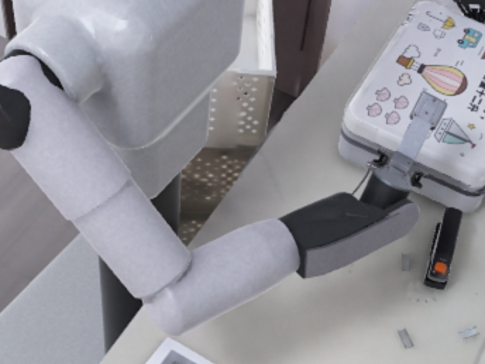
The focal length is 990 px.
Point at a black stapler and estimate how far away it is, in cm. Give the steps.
Pixel: (447, 236)
Edge pixels: (433, 287), (452, 207)
Apparent size = √((452 − 433)² + (287 − 207)²) = 82 px
Actual size ≈ 13.1 cm
Distance = focal length × actual size ÷ apparent size = 990 × 13.1 ÷ 82 = 158.2 cm
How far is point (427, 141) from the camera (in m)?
1.61
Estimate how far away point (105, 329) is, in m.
1.80
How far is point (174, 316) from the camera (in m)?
1.16
